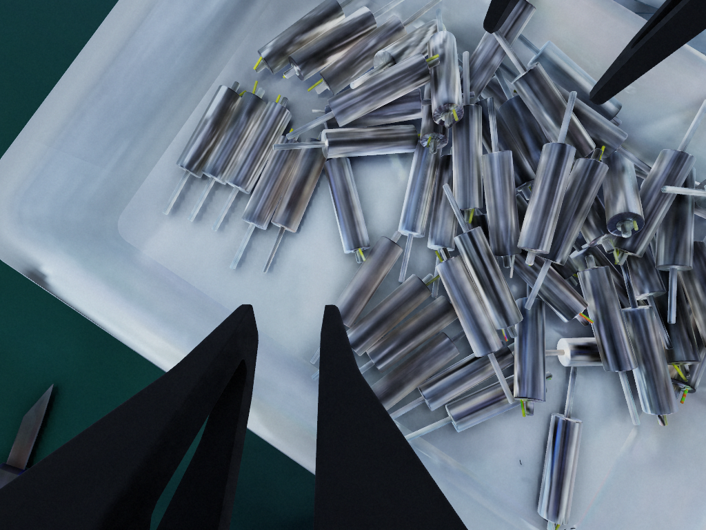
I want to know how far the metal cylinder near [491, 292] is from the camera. Around 20.3 cm.
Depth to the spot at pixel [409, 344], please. Around 21.5 cm.
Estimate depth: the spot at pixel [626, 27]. I'd say 18.9 cm.
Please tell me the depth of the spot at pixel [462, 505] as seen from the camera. Roughly 19.5 cm from the viewpoint.
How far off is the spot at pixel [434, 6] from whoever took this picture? Close to 23.4 cm.
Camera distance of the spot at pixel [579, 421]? The camera is 21.3 cm from the spot at pixel [579, 421].
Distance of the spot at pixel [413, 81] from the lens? I'd estimate 20.2 cm.
